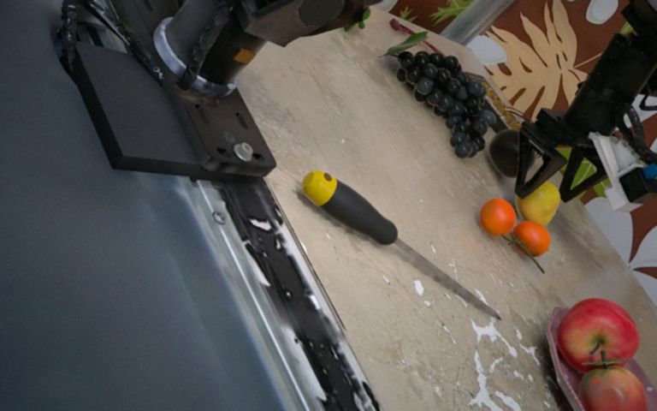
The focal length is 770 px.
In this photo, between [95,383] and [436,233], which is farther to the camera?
[436,233]

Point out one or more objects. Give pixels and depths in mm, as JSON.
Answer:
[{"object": "black fake grapes", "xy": [442, 78], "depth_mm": 920}, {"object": "screwdriver", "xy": [343, 206], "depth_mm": 610}, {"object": "red fake fruit", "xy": [605, 382], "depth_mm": 666}]

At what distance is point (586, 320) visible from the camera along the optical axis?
70.9cm

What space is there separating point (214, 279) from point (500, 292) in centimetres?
37.1

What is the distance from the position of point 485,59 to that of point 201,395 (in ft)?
3.333

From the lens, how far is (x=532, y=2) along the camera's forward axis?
4.146ft

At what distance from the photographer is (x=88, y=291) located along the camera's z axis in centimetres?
40.6

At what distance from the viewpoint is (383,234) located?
637 mm

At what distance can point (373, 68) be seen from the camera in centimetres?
91.5

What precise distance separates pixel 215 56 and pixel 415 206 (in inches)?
11.22

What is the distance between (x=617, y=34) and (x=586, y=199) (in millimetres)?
406

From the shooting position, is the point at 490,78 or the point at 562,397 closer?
the point at 562,397

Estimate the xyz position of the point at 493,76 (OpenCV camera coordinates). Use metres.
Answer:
(0.276, -0.216, 1.299)

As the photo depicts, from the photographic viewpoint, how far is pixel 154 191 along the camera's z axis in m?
0.495

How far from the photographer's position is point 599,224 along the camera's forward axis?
1.180 m

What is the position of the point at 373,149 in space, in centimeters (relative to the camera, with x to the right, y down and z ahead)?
(4.5, -5.6, 77.0)

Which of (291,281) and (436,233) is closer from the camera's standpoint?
(291,281)

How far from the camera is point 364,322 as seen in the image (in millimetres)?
568
